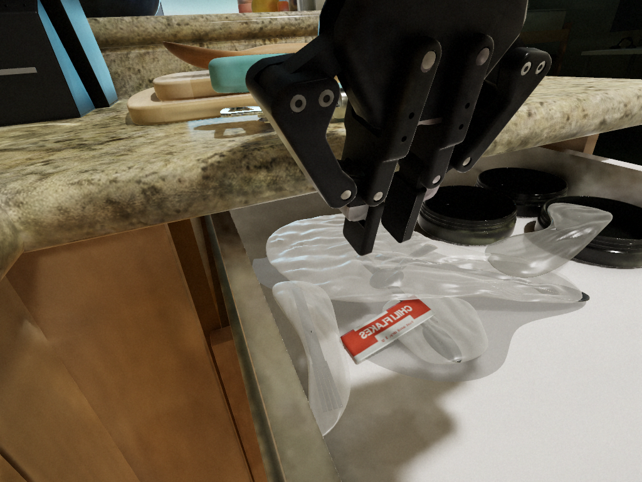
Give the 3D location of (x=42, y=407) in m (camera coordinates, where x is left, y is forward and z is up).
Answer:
(0.171, 0.205, -0.102)

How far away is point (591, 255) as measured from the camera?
0.922ft

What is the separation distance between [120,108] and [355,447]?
1.581 feet

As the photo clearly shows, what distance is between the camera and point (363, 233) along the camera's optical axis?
0.17 metres

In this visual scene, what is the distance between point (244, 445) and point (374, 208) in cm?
32.8

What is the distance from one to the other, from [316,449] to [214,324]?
206mm

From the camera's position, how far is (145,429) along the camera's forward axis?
297mm

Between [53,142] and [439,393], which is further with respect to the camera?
[53,142]

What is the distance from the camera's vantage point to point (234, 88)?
241 millimetres

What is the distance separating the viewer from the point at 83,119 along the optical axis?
365mm

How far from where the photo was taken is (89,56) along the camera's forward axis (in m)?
0.41

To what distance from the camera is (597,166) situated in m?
0.35

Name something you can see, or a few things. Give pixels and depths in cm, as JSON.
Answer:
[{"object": "red spice packet", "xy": [382, 330], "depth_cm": 22.4}]

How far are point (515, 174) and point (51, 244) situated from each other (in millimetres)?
476

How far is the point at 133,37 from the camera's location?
51.6cm

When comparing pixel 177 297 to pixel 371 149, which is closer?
pixel 371 149

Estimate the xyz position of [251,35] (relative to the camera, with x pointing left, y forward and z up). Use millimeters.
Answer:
(120, 575, 355)

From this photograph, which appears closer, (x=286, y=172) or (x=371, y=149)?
(x=371, y=149)
